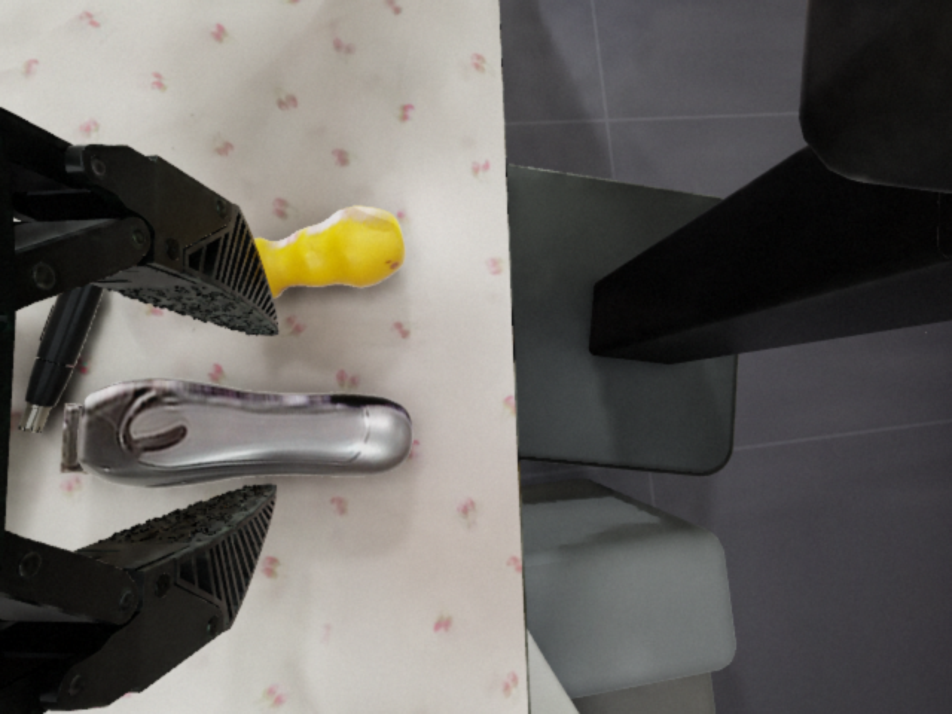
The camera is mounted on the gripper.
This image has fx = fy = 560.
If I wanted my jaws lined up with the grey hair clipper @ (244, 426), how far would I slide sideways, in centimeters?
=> 1.4 cm left, more or less.
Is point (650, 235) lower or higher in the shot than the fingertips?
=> Point (650, 235) is higher in the shot.
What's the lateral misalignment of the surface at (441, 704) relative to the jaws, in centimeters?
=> About 5.4 cm right, I think.
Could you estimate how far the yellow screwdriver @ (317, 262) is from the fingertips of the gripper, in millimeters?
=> About 63 mm from the yellow screwdriver @ (317, 262).
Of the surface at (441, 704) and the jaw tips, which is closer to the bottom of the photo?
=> The surface at (441, 704) is closer to the bottom edge than the jaw tips.
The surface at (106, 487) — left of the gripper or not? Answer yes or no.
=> yes
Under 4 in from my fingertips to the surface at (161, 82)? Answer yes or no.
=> no
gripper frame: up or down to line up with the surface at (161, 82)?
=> Move the gripper up.
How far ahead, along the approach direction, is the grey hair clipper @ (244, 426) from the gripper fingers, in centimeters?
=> Approximately 1.2 cm.
